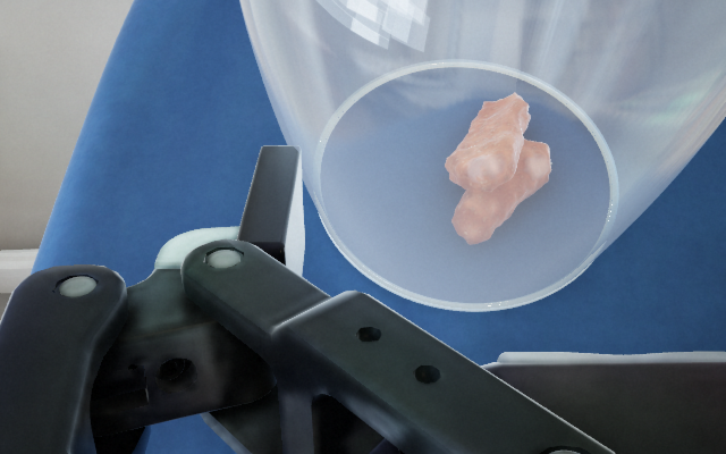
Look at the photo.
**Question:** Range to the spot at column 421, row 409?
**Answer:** 8.5 cm

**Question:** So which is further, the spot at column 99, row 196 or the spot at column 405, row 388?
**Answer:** The spot at column 99, row 196

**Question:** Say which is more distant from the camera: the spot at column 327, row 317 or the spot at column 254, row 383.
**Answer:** The spot at column 254, row 383

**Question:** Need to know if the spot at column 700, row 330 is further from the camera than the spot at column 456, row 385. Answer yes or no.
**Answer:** Yes

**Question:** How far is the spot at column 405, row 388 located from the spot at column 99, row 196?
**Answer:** 13.2 cm

